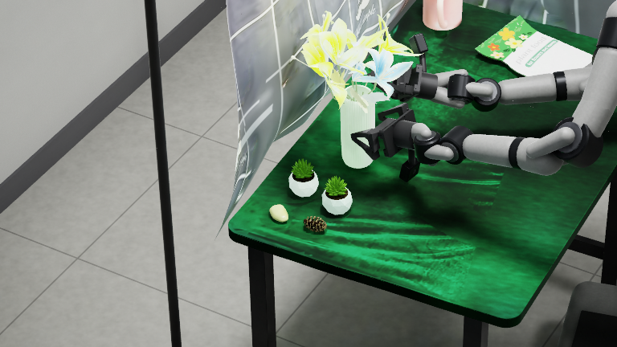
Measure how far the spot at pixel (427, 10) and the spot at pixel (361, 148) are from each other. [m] roughly 0.57 m
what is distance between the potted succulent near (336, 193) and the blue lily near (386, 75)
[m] roughly 0.27 m
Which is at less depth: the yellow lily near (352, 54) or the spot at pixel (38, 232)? the yellow lily near (352, 54)
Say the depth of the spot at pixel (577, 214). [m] roughly 4.30 m
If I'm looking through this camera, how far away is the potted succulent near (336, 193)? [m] roughly 4.28 m
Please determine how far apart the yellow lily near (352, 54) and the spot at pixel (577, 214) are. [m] roughly 0.58 m
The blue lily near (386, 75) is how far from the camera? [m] roughly 4.28 m
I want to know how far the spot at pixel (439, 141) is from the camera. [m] roughly 4.18 m
